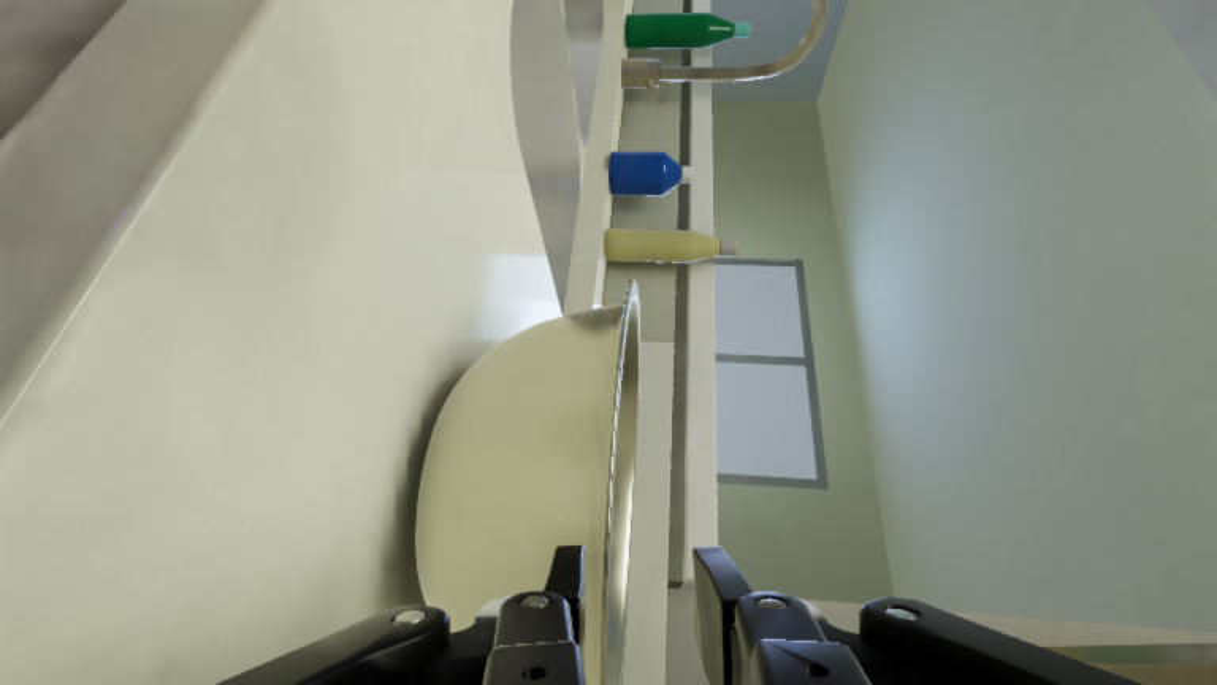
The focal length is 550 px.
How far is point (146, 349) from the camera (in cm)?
9.7
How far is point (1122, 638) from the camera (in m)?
0.604
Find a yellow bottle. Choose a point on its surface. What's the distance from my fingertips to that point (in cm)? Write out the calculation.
Where the fingertips would meet: pixel (640, 588), depth: about 13.6 cm
Yellow bottle: pixel (625, 246), depth: about 82.3 cm
Forward = object depth - fingertip depth = 82.3 - 13.6 = 68.7 cm
Right of the fingertips: about 1.7 cm
Down from the fingertips: about -20.4 cm
Straight-line distance = sqrt(forward^2 + right^2 + down^2) = sqrt(68.7^2 + 1.7^2 + (-20.4)^2) = 71.7 cm
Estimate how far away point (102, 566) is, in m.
0.091
